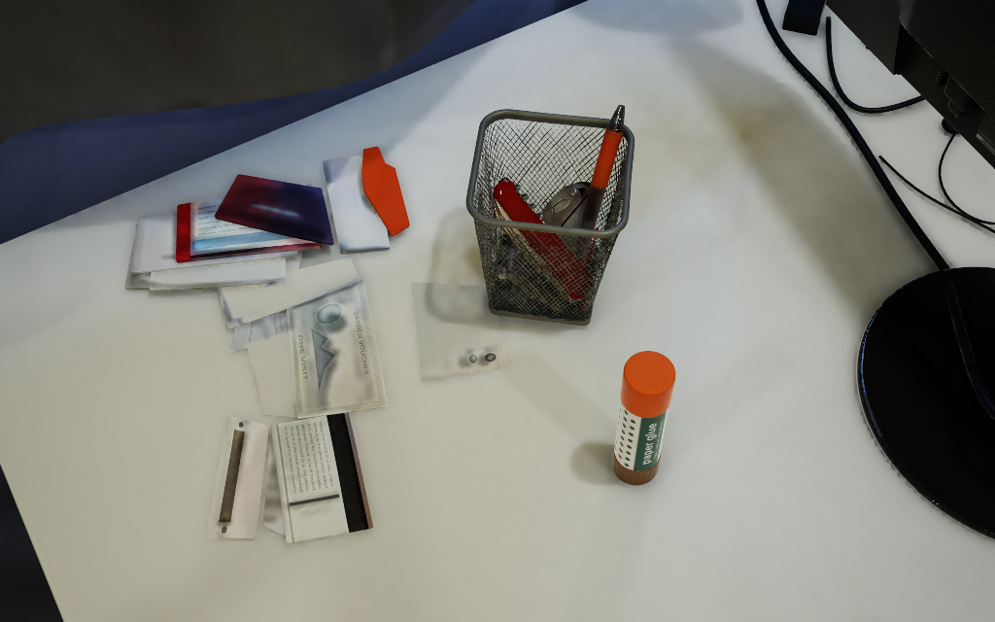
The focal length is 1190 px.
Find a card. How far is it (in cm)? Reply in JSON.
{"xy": [313, 502], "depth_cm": 71.6}
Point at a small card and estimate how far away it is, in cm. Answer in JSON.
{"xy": [242, 488], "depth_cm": 72.3}
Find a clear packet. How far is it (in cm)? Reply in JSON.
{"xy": [462, 324], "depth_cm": 79.4}
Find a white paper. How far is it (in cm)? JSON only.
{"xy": [231, 271], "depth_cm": 81.7}
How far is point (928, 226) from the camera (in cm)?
84.1
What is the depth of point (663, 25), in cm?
97.2
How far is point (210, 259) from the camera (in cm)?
82.1
